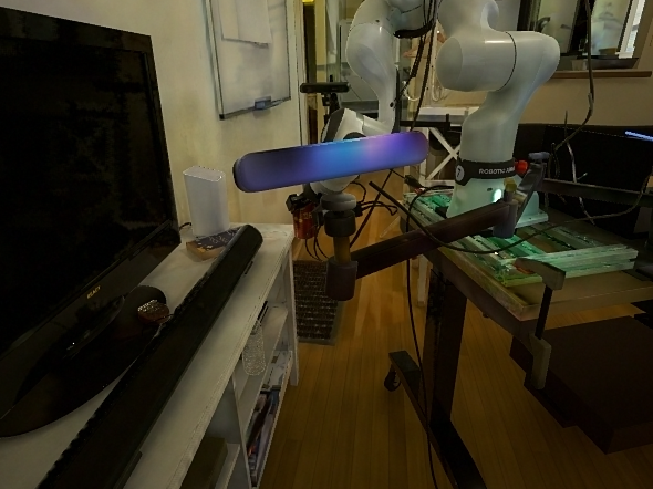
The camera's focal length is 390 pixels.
- 3D distance between the spot at (609, 414) and the black soundbar at (82, 479): 1.255 meters.
- the white router tower at (206, 195) camera range: 1.151 meters.
- the spot at (265, 331) or the black soundbar at (82, 479) farther away: The spot at (265, 331).
- depth to the spot at (609, 414): 1.079 meters.
